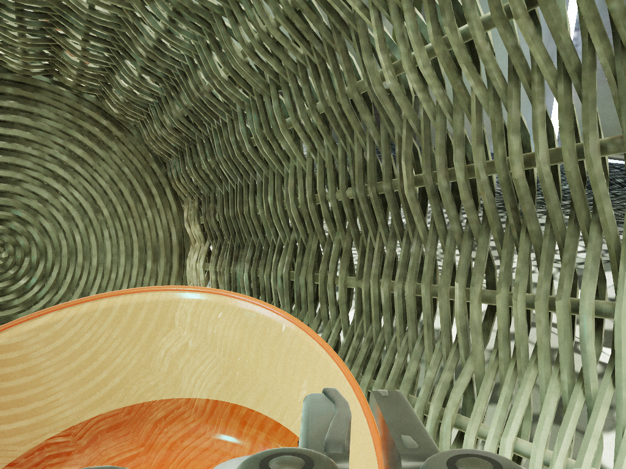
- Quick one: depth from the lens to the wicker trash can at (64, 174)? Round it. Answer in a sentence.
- It's 0.27m away.
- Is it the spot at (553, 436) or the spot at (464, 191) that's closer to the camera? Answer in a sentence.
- The spot at (464, 191) sits closer.
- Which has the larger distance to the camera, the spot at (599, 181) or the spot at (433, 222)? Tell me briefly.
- Probably the spot at (433, 222).
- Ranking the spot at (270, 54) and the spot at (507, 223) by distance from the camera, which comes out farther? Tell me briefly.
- The spot at (270, 54), by depth.
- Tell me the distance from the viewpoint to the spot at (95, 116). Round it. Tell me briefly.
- 0.28m or so.
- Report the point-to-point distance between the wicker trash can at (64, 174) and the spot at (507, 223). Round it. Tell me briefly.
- Close to 0.22m.
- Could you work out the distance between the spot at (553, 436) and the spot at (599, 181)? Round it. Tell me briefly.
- Close to 0.18m.
